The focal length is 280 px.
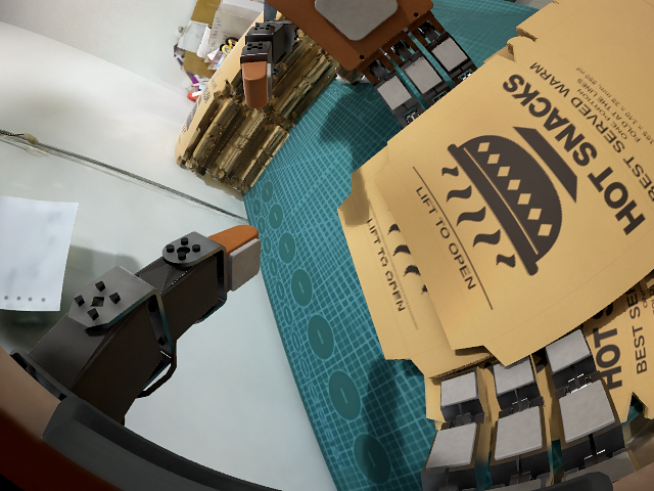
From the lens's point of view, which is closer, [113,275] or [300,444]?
[113,275]

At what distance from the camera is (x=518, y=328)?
146 millimetres

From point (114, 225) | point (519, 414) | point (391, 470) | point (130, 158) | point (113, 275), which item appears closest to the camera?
point (113, 275)

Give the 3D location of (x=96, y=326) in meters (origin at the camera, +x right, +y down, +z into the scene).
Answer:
(-0.071, 0.025, 0.065)

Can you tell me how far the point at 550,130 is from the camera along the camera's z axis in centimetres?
14.6

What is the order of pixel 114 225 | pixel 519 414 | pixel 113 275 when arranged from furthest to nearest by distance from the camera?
pixel 114 225, pixel 519 414, pixel 113 275

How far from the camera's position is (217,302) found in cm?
13.8

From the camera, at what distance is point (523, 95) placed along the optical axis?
0.527 ft

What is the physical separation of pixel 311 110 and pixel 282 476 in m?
0.584

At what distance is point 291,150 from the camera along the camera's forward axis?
519 mm

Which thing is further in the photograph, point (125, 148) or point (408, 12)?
point (125, 148)

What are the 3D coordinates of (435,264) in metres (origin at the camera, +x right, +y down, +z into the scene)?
(0.078, 0.014, 0.195)

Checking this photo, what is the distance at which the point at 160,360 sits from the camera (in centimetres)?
10.2

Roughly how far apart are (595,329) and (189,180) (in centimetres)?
64.8

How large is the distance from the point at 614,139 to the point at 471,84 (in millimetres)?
126

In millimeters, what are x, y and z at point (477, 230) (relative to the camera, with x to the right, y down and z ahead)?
(104, -10, 177)

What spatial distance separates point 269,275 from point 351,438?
10.99 inches

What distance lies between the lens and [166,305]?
96 mm

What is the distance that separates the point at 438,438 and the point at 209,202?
1.753ft

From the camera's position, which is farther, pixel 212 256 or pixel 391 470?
pixel 391 470

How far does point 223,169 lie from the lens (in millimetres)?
541

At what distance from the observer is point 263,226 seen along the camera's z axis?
0.513 m

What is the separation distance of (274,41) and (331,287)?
0.928 ft
